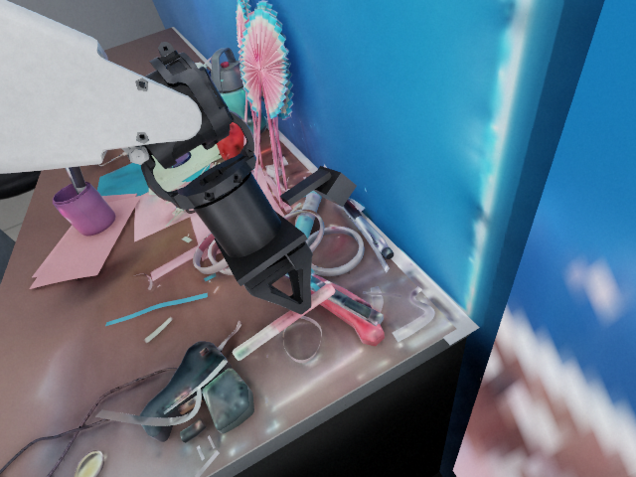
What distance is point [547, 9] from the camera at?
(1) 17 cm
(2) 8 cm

1

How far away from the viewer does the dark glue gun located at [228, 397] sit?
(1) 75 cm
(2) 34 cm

2

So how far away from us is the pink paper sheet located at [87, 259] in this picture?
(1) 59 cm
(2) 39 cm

1

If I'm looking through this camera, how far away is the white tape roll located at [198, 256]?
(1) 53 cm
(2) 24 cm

1

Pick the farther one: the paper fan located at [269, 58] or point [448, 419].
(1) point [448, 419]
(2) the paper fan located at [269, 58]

1

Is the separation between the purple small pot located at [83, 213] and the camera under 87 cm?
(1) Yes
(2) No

1

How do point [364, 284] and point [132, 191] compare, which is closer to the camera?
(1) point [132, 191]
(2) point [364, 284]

2

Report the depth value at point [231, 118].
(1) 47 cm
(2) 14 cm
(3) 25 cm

3

